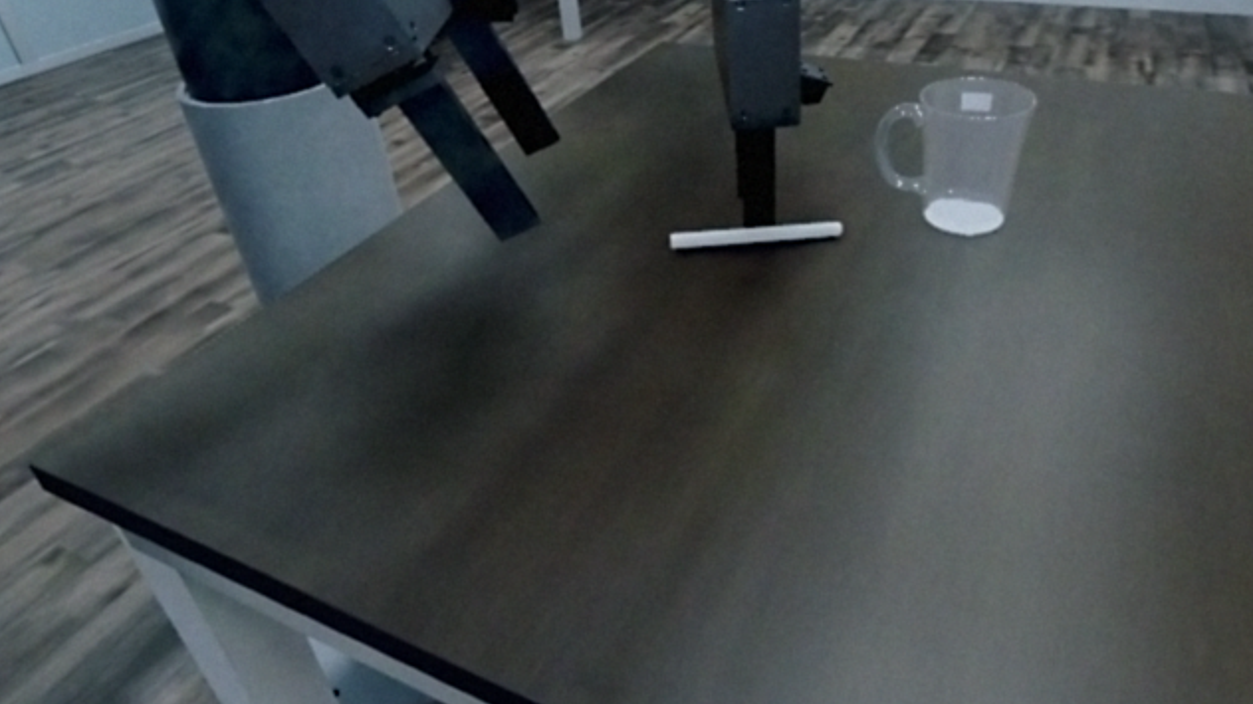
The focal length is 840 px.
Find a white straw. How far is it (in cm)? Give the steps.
Position in the image: (792, 233)
Edges: (670, 241), (842, 228)
Apparent span = √((842 − 670)² + (241 − 228)²) = 172 px
Real span ≈ 13.5 cm
Distance = focal length × real span / apparent span = 840 × 13.5 / 172 = 65.9 cm
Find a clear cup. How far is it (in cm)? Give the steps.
Position in the image: (980, 155)
Edges: (928, 221), (967, 77)
Apparent span = √((967 − 928)² + (221 − 77)²) = 149 px
Real span ≈ 11.8 cm
Distance = focal length × real span / apparent span = 840 × 11.8 / 149 = 66.5 cm
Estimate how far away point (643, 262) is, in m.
0.650
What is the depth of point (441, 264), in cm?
66.6
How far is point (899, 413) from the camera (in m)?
0.491
